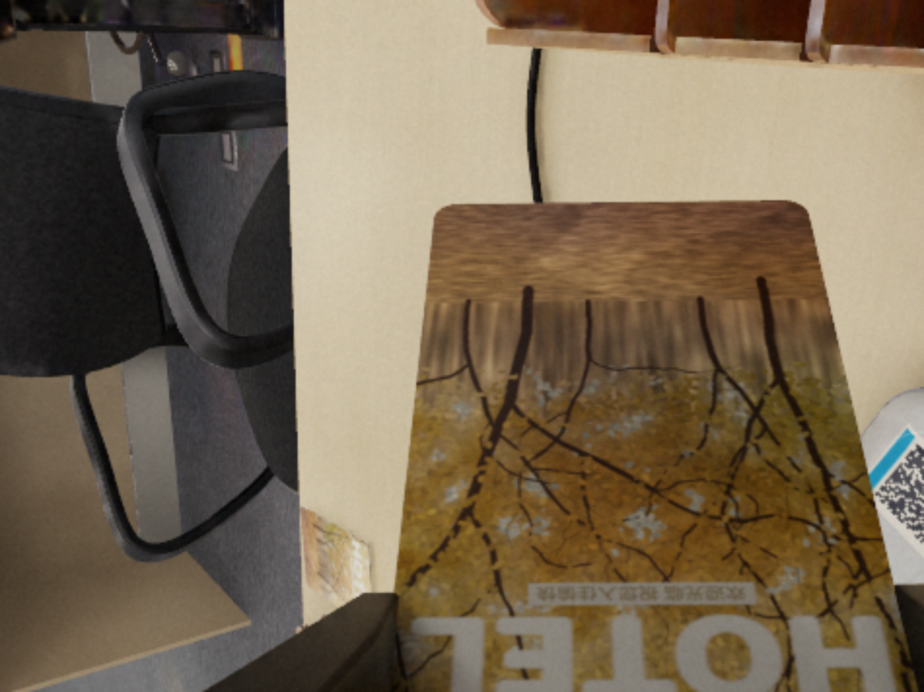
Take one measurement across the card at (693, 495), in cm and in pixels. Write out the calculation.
Actual span ≈ 5.4 cm
Opposite edges: (405, 495), (872, 495)
Apparent span = 872 - 405 = 467 px
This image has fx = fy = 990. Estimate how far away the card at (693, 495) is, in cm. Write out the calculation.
Depth = focal length × actual span / apparent span = 990 × 5.4 / 467 = 11.4 cm
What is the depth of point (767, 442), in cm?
11.8
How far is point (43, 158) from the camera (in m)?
0.969
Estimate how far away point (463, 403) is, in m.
0.122
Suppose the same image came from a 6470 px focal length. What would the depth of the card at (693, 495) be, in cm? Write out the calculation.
Depth = focal length × actual span / apparent span = 6470 × 5.4 / 467 = 74.8 cm
